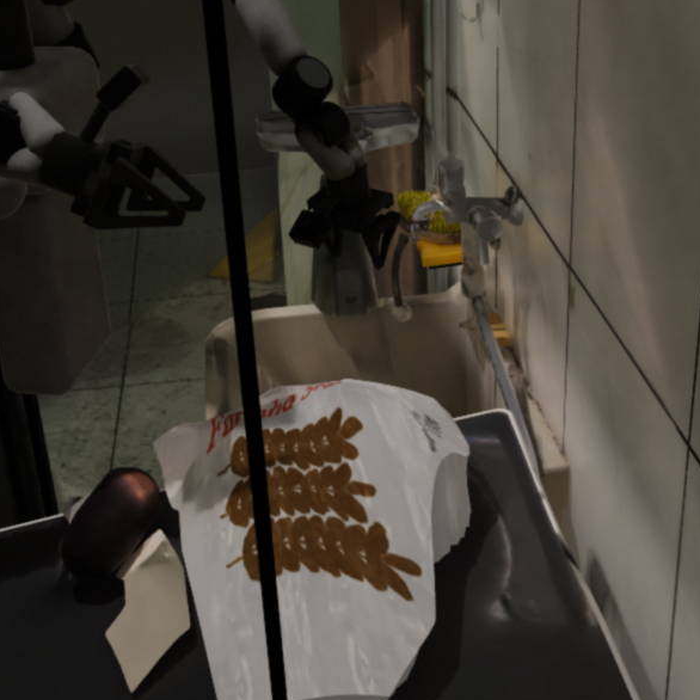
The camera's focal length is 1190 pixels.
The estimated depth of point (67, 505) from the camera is four feet.
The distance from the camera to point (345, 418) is four feet.
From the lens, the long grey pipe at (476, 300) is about five feet away.
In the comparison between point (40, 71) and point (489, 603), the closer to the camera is point (489, 603).
